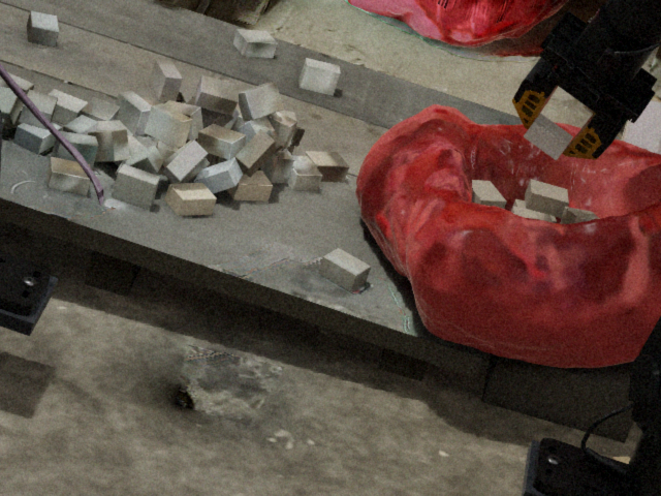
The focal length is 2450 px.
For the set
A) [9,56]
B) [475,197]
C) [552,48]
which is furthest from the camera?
[9,56]

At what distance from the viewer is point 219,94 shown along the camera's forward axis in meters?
2.220

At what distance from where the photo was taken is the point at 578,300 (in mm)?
2065

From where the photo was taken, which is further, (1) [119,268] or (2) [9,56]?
(2) [9,56]

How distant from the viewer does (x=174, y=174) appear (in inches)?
84.92

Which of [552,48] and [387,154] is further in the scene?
[387,154]

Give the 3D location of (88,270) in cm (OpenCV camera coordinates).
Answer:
(-21.3, 2.0, 215.5)

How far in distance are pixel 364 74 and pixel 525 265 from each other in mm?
535

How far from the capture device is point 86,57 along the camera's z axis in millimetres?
2380

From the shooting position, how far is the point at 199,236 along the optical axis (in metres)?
2.140

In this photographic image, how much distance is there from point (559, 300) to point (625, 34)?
0.230m

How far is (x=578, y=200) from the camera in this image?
2.233m

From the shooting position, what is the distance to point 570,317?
6.771 feet

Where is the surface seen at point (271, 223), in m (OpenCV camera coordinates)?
(-0.053, -0.022, 2.198)

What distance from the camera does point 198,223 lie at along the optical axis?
84.99 inches

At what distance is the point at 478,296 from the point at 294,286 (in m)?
0.168

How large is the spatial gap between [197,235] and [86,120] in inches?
6.31
